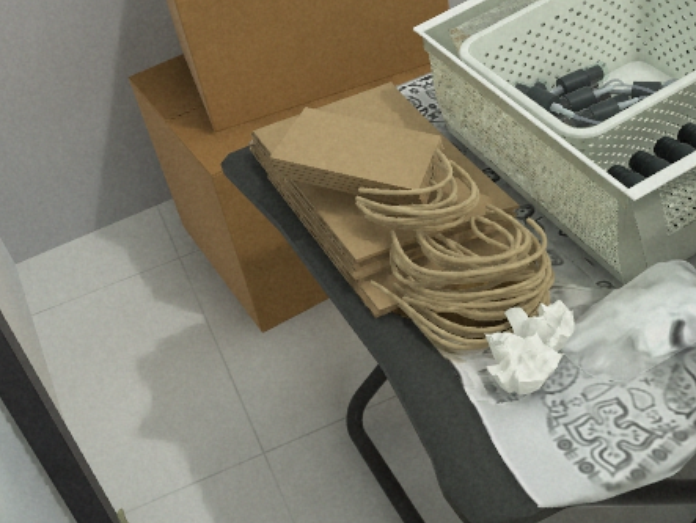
From the lens, the crumpled white tissue near (527, 374) is about 0.58 m away.
Measured point to point, the crumpled white tissue near (527, 374) and the point at (181, 182) are 0.78 m apart.
A straight line from the point at (577, 294) to the point at (143, 80) would be 0.77 m long.
Relative to the camera, the point at (143, 80) sits at a depth of 1.23 m.
The camera is separated from the point at (181, 182) by 1.25 m.
The Euclidean distance from the point at (134, 307) to the point at (11, 124) measures 0.32 m.
